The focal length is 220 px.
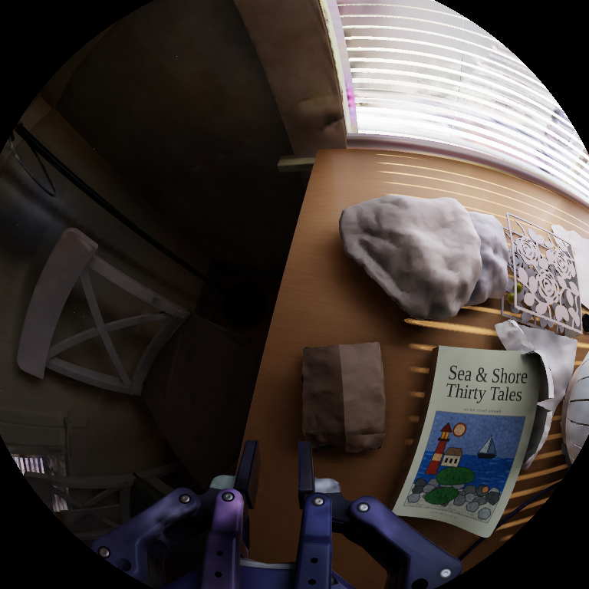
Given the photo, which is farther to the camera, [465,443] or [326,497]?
[465,443]

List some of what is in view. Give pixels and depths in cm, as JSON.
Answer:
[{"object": "openwork floral panel", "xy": [524, 316], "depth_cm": 18.5}, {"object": "paperback book", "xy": [459, 473], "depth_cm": 13.1}, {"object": "chair", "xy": [146, 496], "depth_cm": 43.2}]

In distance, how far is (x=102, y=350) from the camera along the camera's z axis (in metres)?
0.586

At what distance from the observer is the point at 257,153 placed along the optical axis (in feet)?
1.496

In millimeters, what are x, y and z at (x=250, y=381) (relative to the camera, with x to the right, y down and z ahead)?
(-106, 209, 505)

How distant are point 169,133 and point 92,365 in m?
0.781

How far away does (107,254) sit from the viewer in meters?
0.585

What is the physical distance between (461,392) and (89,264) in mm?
679

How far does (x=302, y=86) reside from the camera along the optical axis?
264 millimetres

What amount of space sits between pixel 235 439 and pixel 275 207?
2.146 feet

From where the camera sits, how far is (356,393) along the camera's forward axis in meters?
0.189

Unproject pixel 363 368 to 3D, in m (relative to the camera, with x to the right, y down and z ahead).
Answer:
(0.065, 0.070, 0.198)

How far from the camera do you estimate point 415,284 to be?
0.209 metres

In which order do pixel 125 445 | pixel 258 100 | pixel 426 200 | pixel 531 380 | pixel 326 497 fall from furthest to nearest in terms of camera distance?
1. pixel 125 445
2. pixel 258 100
3. pixel 426 200
4. pixel 531 380
5. pixel 326 497

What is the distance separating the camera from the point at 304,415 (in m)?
0.201

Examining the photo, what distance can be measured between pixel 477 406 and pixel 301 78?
50.8cm

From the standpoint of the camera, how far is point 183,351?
58.3 centimetres

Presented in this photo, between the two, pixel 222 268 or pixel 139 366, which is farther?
pixel 222 268
